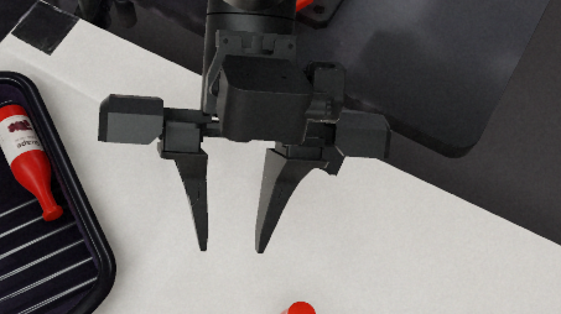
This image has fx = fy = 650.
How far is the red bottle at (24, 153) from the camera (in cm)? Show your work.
Real size ≈ 11.0 cm
Edge pixels: (3, 107), (55, 219)
Size in the image = √((55 − 3)² + (219 − 107)²) = 123 px
Distance from the camera = focal length × real size / size in the image = 650 × 11.0 / 123 = 58.1 cm
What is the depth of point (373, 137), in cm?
41.2
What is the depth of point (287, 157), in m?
0.417
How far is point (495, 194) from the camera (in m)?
1.342
